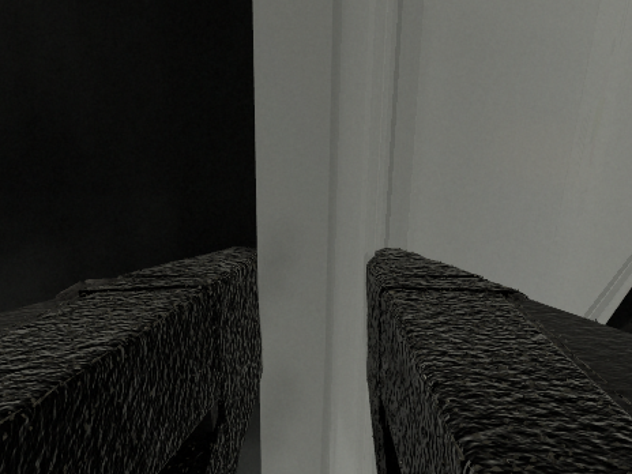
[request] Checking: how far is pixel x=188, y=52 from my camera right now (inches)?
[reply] 4 inches
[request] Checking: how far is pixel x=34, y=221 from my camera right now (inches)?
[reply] 4 inches
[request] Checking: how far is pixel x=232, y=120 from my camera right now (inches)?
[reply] 4 inches
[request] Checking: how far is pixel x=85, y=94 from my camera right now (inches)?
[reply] 4 inches
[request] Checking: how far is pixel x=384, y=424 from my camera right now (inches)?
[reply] 3 inches
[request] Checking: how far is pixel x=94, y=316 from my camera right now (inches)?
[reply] 2 inches
